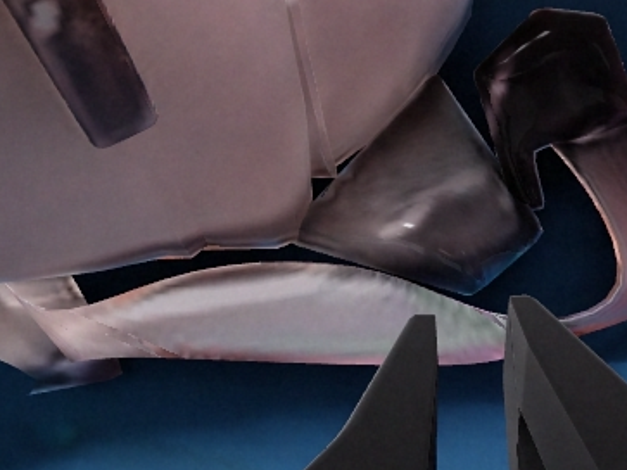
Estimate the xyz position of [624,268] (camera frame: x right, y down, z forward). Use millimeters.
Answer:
(58, 6, 138)

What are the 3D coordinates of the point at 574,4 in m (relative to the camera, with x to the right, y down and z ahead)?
(0.075, -0.066, 0.213)

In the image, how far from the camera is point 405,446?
0.202 ft

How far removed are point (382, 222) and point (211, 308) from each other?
0.039 metres

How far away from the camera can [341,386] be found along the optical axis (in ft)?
0.509

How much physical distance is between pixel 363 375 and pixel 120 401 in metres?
0.048

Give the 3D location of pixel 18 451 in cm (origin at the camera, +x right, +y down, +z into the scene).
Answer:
(-5.5, 4.1, 15.6)

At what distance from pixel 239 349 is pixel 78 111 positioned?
0.189ft

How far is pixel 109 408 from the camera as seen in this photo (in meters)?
0.159

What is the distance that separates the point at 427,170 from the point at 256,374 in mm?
59

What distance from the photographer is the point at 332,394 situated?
0.154 meters

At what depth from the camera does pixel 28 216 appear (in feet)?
0.412

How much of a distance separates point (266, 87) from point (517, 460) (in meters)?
0.078

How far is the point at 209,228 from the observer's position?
16.2 centimetres

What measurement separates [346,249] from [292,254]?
0.53 inches

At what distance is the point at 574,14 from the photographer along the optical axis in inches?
6.24

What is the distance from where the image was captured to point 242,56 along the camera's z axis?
0.413 feet

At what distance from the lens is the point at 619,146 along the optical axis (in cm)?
16.5
